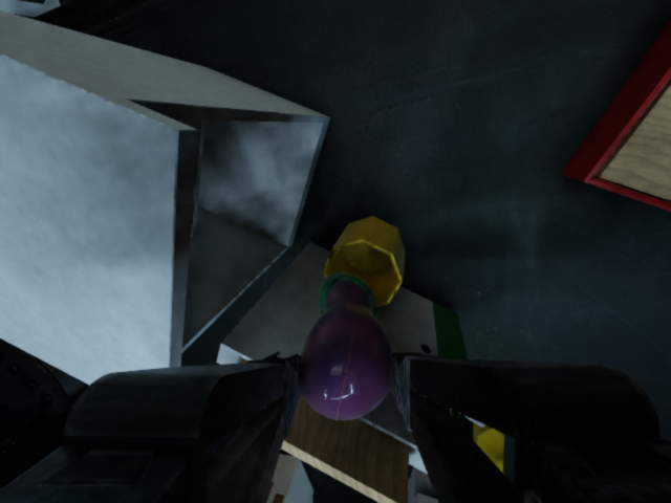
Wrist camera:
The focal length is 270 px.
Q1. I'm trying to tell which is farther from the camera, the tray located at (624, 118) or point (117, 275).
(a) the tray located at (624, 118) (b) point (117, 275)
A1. a

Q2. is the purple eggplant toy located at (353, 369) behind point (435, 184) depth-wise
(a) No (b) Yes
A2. a

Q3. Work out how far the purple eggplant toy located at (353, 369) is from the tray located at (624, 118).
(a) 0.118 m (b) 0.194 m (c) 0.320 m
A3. b

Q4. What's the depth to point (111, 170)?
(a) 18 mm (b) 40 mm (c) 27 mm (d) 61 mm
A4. d

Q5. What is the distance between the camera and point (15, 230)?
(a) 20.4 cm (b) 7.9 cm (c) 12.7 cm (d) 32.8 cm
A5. b

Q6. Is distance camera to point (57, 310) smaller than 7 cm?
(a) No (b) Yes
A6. a

